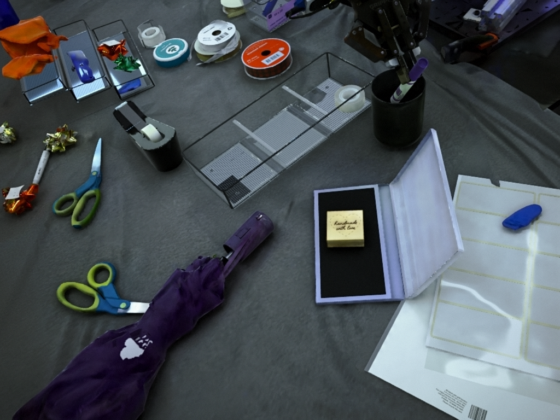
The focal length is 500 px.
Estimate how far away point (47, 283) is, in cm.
76.9
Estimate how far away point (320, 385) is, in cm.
60.2
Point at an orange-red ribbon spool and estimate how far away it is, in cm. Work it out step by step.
Position in the image: (273, 50)
Edge pixels: (243, 64), (290, 53)
Apparent span = √((290 − 243)² + (64 − 53)²) = 48 px
True span ≈ 9.5 cm
Depth = focal length × true span / apparent span = 500 × 9.5 / 48 = 99.0 cm
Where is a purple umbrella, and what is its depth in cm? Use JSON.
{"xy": [115, 356], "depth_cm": 60.1}
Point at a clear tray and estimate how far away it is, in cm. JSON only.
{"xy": [243, 151], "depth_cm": 86.1}
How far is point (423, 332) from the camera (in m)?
0.613
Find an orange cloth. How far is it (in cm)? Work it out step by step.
Position in the image: (29, 47)
Edge pixels: (8, 54), (64, 36)
Apparent span = √((64 − 8)² + (54 − 36)²) = 59 px
True span ≈ 11.7 cm
Depth = focal length × true span / apparent span = 500 × 11.7 / 59 = 99.2 cm
